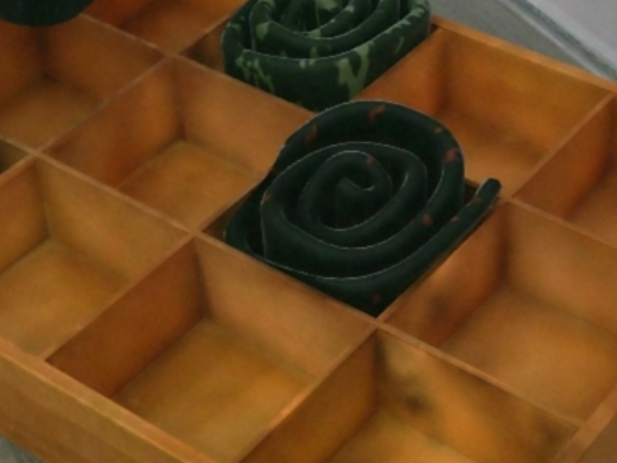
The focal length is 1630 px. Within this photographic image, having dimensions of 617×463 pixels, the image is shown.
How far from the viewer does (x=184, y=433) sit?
1.946 feet

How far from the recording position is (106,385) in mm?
601

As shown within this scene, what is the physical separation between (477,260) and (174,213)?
141mm

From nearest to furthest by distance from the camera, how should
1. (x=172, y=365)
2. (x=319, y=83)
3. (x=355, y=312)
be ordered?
(x=355, y=312), (x=172, y=365), (x=319, y=83)

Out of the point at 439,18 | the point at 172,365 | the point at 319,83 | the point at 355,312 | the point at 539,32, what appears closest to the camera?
the point at 355,312

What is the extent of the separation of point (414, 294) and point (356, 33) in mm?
142

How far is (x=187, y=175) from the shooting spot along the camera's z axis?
706 mm

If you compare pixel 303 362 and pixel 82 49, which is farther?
pixel 82 49

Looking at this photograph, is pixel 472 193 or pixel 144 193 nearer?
pixel 472 193

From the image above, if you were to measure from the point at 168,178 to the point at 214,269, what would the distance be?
0.102m

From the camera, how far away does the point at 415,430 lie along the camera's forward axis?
1.935 feet

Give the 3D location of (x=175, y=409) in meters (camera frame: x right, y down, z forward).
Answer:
(-0.049, 0.066, 0.602)

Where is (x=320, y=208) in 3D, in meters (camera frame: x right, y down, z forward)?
(0.005, -0.009, 0.623)

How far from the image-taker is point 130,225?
2.083 feet

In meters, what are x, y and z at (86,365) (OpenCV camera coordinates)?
(-0.080, 0.048, 0.586)

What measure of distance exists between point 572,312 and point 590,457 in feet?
0.361

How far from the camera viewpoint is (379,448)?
0.584m

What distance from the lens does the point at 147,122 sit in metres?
0.703

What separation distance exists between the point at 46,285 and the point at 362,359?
0.153 meters

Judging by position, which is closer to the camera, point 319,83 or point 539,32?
point 319,83

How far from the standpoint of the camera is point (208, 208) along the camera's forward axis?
0.689m

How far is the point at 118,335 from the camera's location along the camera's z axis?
59.5cm

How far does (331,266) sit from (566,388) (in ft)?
0.325
